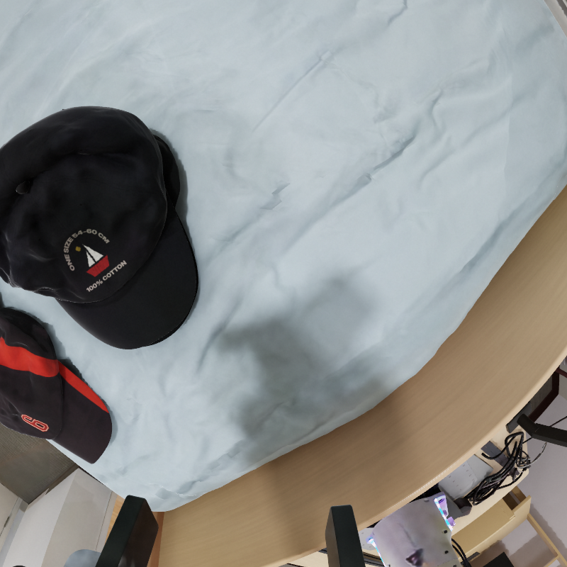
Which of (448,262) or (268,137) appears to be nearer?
(268,137)

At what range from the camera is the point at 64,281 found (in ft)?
0.738

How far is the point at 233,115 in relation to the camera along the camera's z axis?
0.936ft

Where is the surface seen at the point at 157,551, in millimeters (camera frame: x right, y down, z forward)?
(-238, 502, 355)

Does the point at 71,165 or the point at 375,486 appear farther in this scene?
the point at 375,486

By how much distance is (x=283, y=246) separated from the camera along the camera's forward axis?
326 mm

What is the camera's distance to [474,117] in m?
0.309

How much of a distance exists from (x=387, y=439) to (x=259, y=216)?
321 millimetres

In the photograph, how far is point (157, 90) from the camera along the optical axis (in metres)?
0.264

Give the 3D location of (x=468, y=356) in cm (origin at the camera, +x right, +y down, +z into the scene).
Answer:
(26.0, 9.7, 34.6)

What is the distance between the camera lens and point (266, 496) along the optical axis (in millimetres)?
368

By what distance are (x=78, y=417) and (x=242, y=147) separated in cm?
40.6

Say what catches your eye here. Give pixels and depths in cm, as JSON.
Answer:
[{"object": "black cap", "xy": [94, 177], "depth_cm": 19.5}]

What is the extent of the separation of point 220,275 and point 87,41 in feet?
1.167

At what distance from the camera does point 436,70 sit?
0.923 ft

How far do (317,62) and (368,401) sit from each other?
0.431 metres

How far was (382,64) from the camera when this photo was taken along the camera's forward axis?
0.280 m

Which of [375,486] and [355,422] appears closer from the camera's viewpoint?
[375,486]
